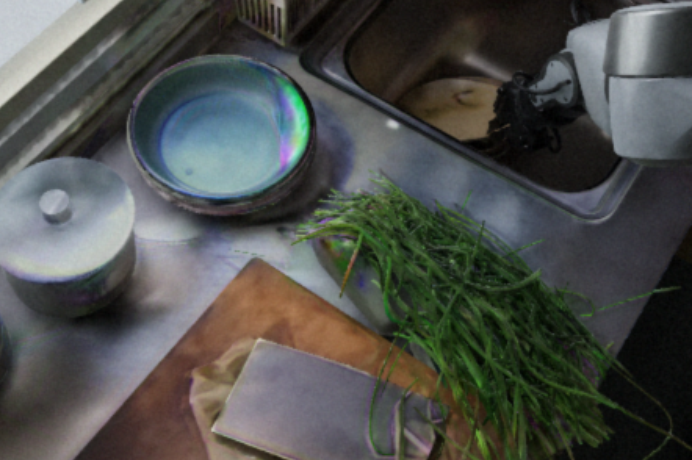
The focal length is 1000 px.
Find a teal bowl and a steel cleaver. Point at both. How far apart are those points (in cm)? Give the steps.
Teal bowl: at (234, 129), depth ≈ 111.5 cm
Steel cleaver: at (334, 407), depth ≈ 92.8 cm
Gap in the image plane ≈ 29.4 cm
Depth gap = 111.5 - 92.8 = 18.7 cm
Distance = √(gap in the image plane² + depth gap²) = √(29.4² + 18.7²) = 34.8 cm
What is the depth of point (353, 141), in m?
1.137
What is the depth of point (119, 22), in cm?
107.7
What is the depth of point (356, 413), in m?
0.925
